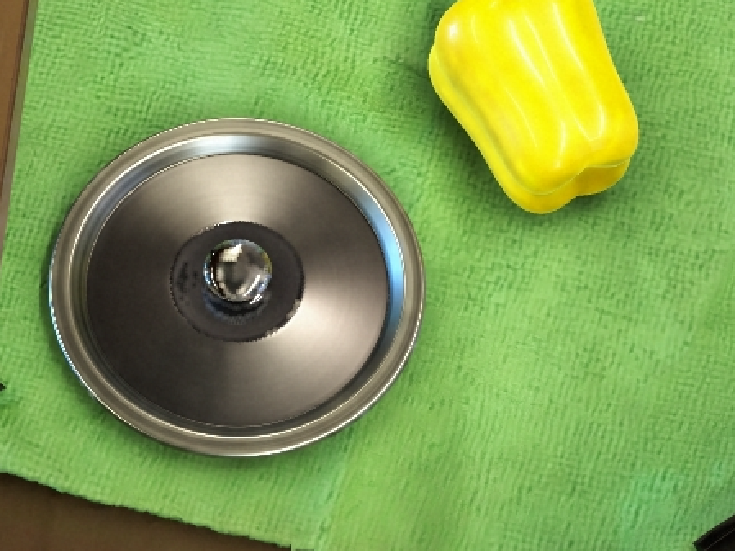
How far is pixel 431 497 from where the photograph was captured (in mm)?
844

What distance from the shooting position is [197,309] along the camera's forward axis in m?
0.855

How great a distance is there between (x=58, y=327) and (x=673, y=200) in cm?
16.8

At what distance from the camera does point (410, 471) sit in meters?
0.847

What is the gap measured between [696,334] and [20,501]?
181 mm

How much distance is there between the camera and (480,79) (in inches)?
33.52

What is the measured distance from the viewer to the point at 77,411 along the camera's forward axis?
850 millimetres

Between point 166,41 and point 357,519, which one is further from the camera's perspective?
point 166,41

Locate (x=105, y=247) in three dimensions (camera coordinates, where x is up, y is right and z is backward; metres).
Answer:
(0.007, -0.069, -0.866)

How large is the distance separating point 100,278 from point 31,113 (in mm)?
55

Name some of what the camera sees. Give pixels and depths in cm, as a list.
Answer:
- yellow pepper (565,82): 84.9 cm
- silver pot lid (228,303): 85.6 cm

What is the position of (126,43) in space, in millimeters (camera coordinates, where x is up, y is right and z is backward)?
(64, -66, -897)

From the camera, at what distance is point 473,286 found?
868 millimetres

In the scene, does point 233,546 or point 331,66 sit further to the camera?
point 331,66

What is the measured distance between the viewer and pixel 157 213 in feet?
2.853

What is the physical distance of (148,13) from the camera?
0.901 metres

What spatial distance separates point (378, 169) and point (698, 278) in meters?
0.090
